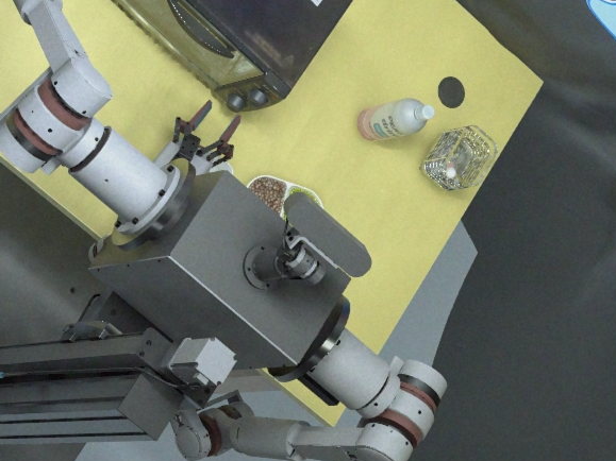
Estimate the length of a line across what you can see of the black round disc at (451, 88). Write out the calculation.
Physical size ≈ 5.9 cm
Opposite edges: (451, 76), (451, 108)
Size in the image = 108 - 76 = 32 px
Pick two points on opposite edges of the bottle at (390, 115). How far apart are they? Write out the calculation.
Physical size ≈ 6.5 cm
Opposite edges: (387, 102), (395, 137)
Size in the image = √((395 - 387)² + (137 - 102)²) = 36 px
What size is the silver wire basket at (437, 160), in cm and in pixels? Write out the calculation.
Physical size ≈ 14.2 cm
Opposite edges: (439, 190), (478, 126)
Size in the image = √((478 - 439)² + (190 - 126)²) = 75 px
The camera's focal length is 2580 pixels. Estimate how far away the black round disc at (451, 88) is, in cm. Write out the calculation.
Distance from the camera = focal length × physical size / size in the image = 2580 × 5.9 / 32 = 475.7 cm
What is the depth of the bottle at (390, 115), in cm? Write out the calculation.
Distance from the camera = focal length × physical size / size in the image = 2580 × 6.5 / 36 = 465.8 cm
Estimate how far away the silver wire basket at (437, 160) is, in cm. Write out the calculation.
Distance from the camera = focal length × physical size / size in the image = 2580 × 14.2 / 75 = 488.5 cm
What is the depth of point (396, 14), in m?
4.74
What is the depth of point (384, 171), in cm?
469.3
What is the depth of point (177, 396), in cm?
383.2
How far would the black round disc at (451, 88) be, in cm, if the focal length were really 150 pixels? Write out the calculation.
Distance from the camera = focal length × physical size / size in the image = 150 × 5.9 / 32 = 27.7 cm
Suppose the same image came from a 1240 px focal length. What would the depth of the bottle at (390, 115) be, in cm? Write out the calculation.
Distance from the camera = focal length × physical size / size in the image = 1240 × 6.5 / 36 = 223.9 cm
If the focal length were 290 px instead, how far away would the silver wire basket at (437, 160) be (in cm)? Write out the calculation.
Distance from the camera = focal length × physical size / size in the image = 290 × 14.2 / 75 = 54.9 cm
